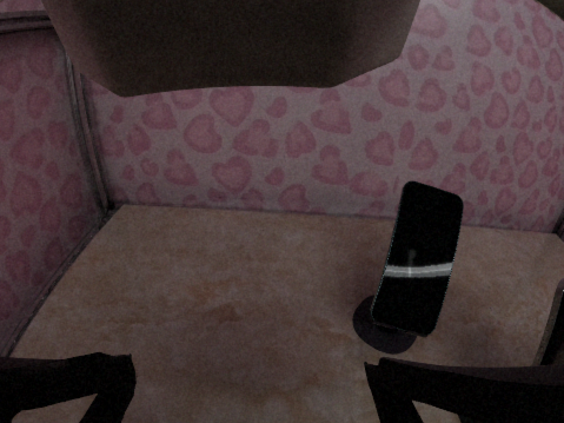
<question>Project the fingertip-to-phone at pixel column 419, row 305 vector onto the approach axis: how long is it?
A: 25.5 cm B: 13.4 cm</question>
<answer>B</answer>
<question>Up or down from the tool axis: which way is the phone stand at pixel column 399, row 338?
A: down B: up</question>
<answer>A</answer>
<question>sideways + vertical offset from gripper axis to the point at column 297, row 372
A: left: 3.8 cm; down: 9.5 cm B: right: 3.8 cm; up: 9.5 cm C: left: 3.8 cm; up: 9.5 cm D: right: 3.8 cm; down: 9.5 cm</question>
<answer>D</answer>
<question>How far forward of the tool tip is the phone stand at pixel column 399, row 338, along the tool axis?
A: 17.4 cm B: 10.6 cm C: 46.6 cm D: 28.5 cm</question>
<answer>A</answer>
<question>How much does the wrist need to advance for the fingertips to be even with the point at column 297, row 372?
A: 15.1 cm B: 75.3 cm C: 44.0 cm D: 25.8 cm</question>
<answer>A</answer>
